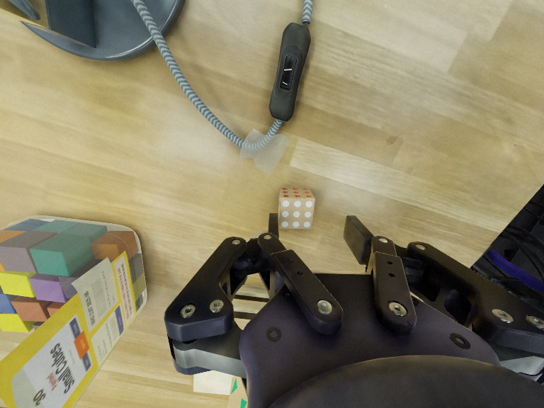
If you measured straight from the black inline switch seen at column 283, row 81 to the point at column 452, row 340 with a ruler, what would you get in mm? 161 mm
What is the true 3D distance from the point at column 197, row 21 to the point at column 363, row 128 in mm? 154 mm
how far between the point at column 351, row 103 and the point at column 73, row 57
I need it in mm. 225 mm
